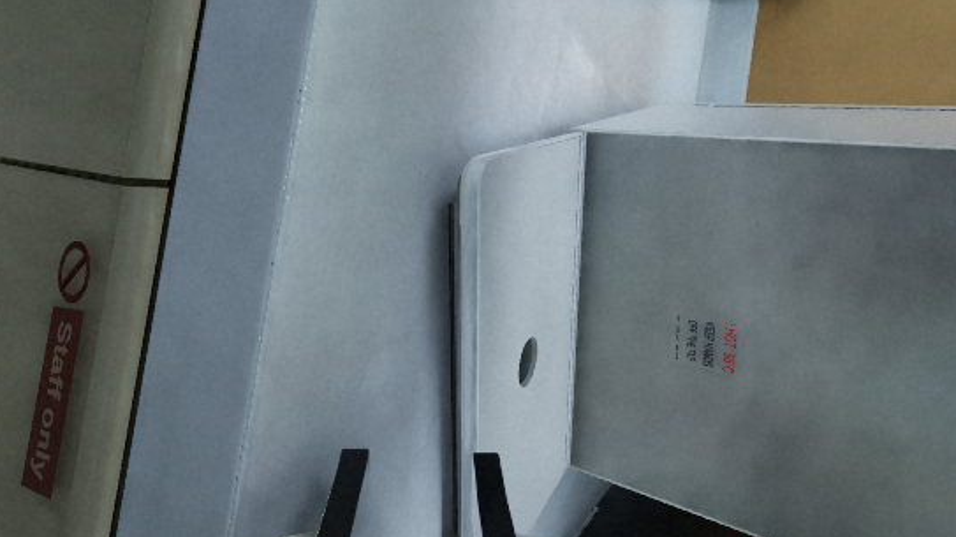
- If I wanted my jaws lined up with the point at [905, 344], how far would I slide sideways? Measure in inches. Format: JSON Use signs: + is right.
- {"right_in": 6.9}
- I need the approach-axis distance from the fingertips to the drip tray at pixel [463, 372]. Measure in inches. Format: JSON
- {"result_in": 1.8}
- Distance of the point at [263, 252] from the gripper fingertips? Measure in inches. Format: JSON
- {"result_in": 2.9}
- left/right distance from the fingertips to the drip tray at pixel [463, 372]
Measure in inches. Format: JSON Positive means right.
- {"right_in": 0.5}
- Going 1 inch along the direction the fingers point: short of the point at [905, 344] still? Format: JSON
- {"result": true}
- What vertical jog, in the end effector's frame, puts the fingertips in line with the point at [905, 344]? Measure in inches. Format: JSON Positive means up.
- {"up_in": 0.3}
